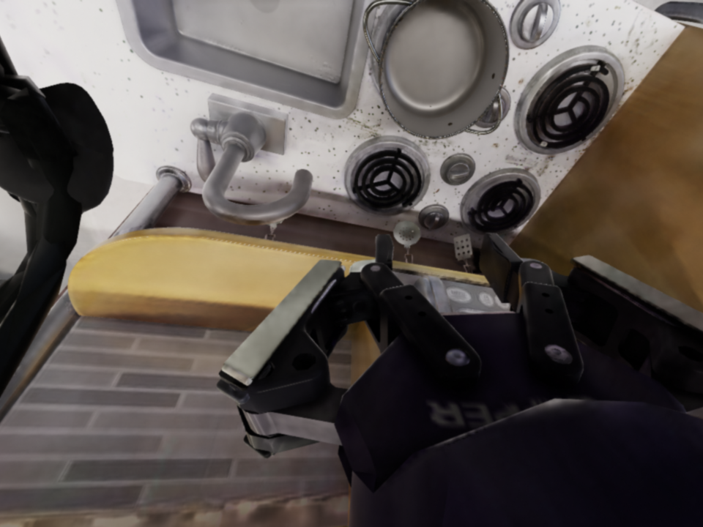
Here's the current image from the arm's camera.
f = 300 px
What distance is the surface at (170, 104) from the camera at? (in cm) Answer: 41 centimetres
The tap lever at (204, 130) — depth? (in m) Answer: 0.38 metres
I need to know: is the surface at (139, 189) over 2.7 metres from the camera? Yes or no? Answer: no
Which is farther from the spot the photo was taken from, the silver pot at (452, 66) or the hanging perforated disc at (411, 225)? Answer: the hanging perforated disc
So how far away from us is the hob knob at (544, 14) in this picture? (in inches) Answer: 11 inches
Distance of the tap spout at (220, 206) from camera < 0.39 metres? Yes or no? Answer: yes
